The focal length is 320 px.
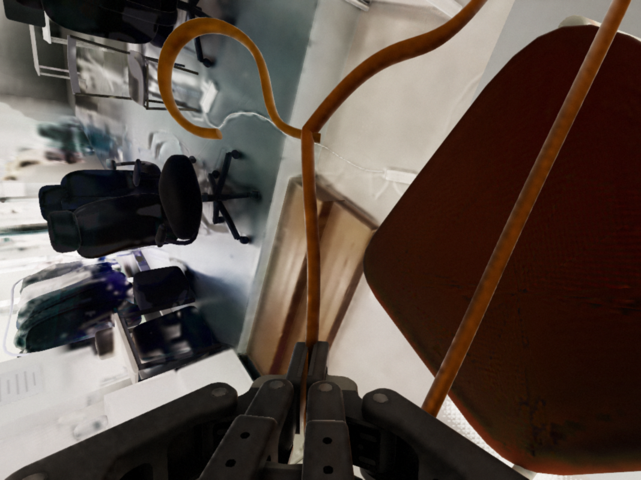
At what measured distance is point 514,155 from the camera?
304 millimetres

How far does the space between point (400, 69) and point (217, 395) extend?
1.916 meters

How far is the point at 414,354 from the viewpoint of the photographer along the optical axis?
1876mm

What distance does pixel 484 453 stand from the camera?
0.082 meters

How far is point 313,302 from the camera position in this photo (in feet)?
0.492

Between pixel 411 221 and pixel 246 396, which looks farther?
pixel 411 221

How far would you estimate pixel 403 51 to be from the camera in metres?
0.157

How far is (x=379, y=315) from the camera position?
6.680ft

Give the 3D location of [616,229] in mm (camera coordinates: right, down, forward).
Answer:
(235, -8, 255)

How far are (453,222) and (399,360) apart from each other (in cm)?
178.9

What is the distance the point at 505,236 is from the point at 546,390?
270 millimetres

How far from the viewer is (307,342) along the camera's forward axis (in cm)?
15.0

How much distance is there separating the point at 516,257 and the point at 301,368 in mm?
281

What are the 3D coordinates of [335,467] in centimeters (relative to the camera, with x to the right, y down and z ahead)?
(0.4, 5.2, 7.4)

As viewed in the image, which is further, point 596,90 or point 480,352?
point 480,352

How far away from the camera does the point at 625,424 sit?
0.277m

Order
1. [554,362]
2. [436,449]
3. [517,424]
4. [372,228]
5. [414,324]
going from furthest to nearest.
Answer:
[372,228] > [414,324] > [517,424] > [554,362] > [436,449]
